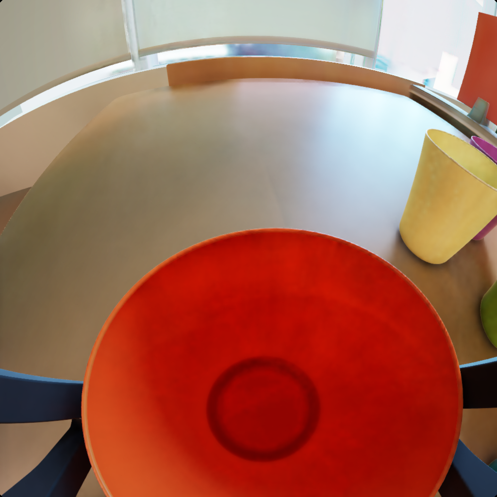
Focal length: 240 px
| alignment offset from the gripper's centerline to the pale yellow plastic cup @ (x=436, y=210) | Right 120 mm, then up 78 mm. |
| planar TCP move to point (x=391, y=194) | Right 142 mm, then up 118 mm. |
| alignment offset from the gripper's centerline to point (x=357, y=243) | Right 80 mm, then up 63 mm. |
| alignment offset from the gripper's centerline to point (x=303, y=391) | Right 27 mm, then down 20 mm. |
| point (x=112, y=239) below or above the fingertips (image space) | Above. |
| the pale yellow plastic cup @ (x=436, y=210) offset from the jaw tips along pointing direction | 58 mm. |
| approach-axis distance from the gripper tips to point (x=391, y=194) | 140 mm. |
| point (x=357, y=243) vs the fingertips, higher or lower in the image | Higher. |
